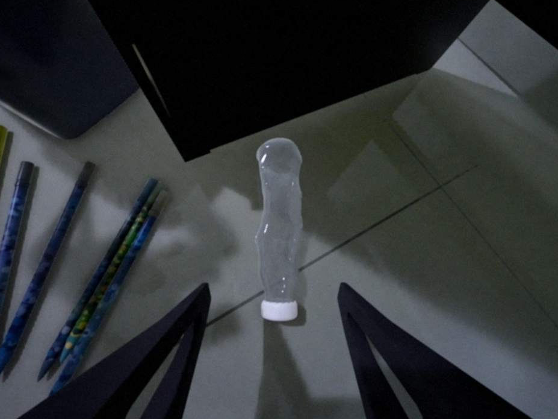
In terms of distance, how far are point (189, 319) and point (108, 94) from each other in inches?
10.00

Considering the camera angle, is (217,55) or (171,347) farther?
(217,55)

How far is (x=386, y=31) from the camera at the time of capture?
19.5 cm

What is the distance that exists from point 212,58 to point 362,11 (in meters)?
0.133

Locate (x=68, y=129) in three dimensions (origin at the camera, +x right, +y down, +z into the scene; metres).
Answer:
(-0.214, -0.080, 0.187)

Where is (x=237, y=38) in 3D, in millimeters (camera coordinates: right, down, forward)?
(-29, -115, 130)

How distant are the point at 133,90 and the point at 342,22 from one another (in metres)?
0.234

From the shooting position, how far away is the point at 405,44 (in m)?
0.228

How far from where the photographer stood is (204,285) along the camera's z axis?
10.1 cm

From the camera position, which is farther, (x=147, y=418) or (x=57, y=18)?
(x=57, y=18)

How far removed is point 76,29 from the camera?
157 mm

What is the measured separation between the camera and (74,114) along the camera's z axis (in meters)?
0.185

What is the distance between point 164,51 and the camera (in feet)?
0.377

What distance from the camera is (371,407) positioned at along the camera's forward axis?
76 mm

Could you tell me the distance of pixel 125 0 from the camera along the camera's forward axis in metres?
0.091

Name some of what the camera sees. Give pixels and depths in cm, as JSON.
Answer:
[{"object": "clear bottle", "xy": [279, 198], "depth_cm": 16.5}]

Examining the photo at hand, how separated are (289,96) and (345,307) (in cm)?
19.9

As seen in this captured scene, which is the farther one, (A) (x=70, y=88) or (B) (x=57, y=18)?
(A) (x=70, y=88)
